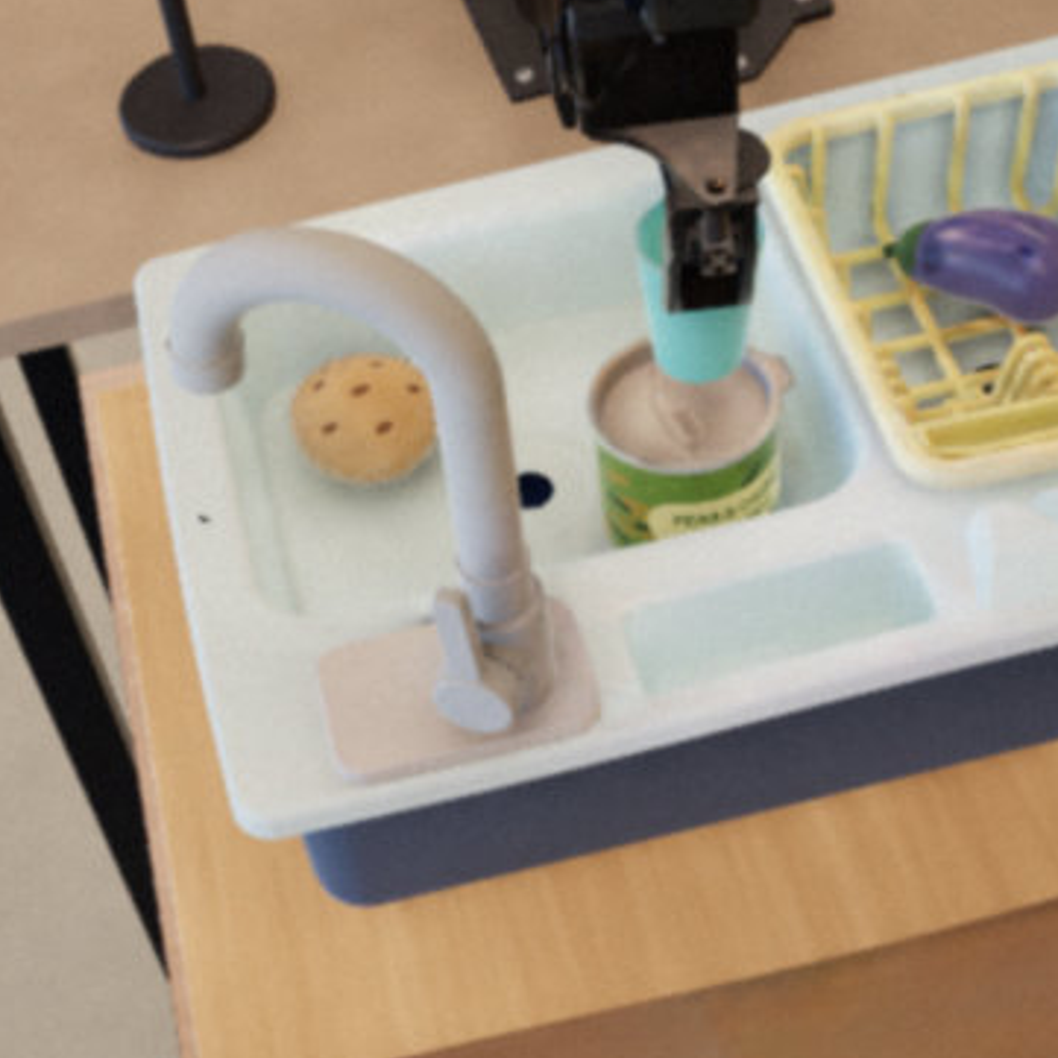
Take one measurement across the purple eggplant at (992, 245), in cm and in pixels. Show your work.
Physical size ≈ 3.6 cm
Edges: (971, 301), (1007, 208)
Size in the image = √((1007 − 971)² + (301 − 208)²) = 100 px
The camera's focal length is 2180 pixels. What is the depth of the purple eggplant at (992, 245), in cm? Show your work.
Depth = focal length × physical size ÷ size in the image = 2180 × 3.6 ÷ 100 = 78.5 cm
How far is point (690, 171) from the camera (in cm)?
61.7
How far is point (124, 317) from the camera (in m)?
0.98
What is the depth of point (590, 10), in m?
0.60
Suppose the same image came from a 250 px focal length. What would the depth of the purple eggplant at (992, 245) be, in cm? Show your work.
Depth = focal length × physical size ÷ size in the image = 250 × 3.6 ÷ 100 = 9.0 cm
